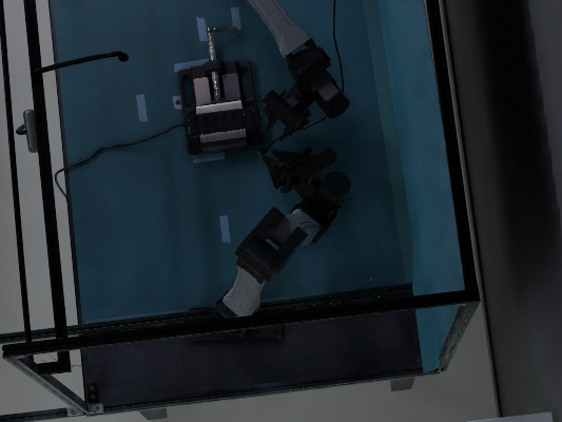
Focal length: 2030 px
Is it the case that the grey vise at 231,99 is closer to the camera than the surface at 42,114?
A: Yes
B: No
B
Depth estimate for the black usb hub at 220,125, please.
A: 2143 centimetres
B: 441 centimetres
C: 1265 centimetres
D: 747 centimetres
B
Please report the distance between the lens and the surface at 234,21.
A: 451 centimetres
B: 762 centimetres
A
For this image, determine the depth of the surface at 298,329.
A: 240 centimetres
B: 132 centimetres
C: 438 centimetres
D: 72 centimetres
C
